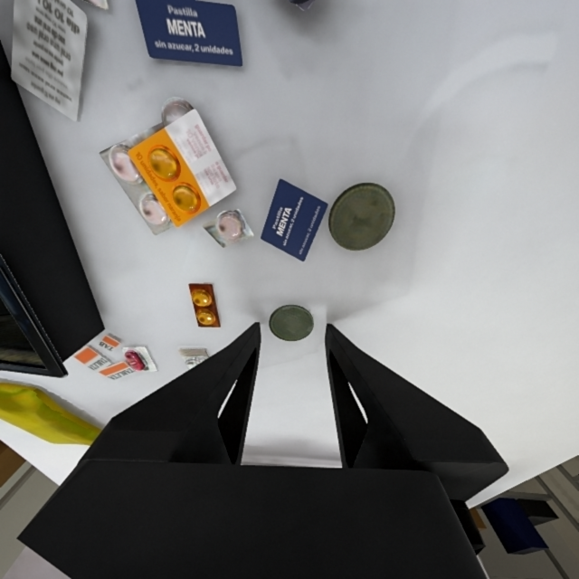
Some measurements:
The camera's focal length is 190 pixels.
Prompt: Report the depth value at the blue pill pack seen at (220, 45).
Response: Approximately 0.06 metres

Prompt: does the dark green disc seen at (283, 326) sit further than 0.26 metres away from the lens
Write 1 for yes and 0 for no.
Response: 0

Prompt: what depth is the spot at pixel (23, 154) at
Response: Approximately 0.08 metres

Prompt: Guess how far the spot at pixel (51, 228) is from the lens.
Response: Approximately 0.09 metres

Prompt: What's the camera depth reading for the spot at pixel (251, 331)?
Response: Approximately 0.10 metres

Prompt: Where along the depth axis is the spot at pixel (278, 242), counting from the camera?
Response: Approximately 0.10 metres

